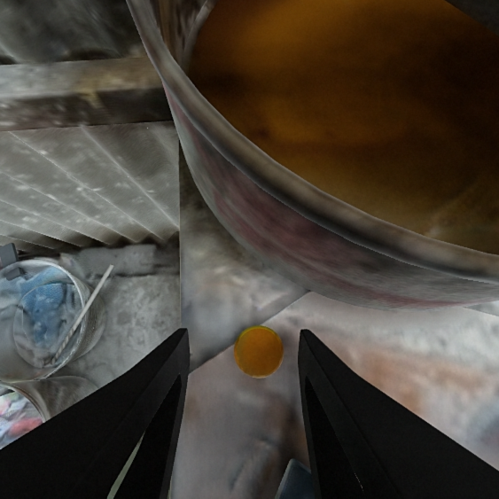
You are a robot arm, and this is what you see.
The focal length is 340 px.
left or right of the gripper, the point at (202, 324)?
Left
Is the point at (155, 159) less than 0.18 m from where the fingers end?
Nope
